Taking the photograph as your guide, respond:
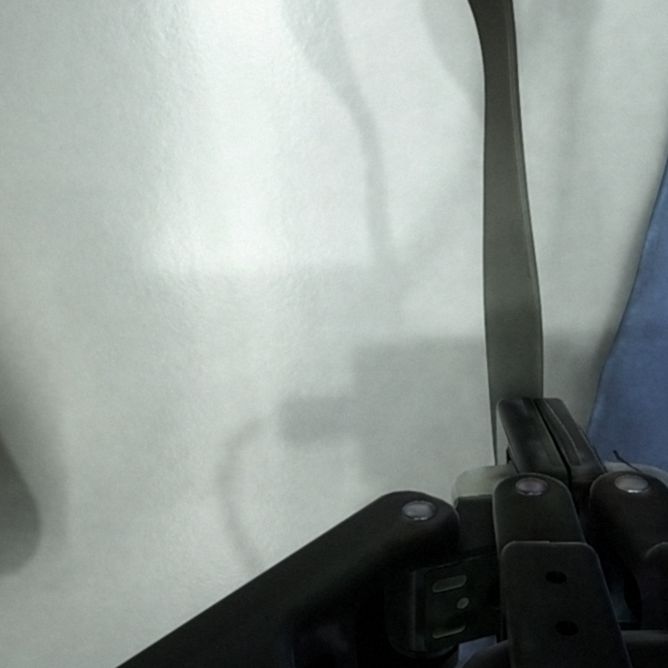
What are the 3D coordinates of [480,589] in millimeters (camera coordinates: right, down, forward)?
(22, 38, 120)

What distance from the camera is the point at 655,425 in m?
0.23

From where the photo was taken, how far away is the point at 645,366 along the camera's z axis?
0.22 m

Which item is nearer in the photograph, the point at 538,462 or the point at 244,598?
the point at 244,598

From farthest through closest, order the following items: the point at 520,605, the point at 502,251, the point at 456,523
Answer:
the point at 502,251 → the point at 456,523 → the point at 520,605

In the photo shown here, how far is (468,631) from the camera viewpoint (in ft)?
0.40

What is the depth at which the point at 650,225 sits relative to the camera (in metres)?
0.21

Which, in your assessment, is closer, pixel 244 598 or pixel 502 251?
pixel 244 598

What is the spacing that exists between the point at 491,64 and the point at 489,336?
0.179 feet

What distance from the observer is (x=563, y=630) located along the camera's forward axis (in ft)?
0.29

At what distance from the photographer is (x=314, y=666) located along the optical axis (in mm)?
108

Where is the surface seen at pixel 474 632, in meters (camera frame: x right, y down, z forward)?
(0.021, 0.045, 0.122)

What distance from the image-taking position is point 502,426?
15.8 centimetres

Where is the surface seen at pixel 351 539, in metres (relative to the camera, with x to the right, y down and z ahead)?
(0.003, 0.029, 0.114)

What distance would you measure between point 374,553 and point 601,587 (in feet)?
0.10

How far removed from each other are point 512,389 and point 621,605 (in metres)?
0.05

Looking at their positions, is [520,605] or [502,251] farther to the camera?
[502,251]

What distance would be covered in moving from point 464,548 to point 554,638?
1.37 inches

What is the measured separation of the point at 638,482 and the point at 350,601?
0.05m

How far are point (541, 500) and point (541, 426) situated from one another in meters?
0.03

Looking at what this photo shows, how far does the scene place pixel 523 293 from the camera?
6.24 inches

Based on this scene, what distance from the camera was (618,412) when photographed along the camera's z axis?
0.23m

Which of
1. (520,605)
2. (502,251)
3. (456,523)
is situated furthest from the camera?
(502,251)
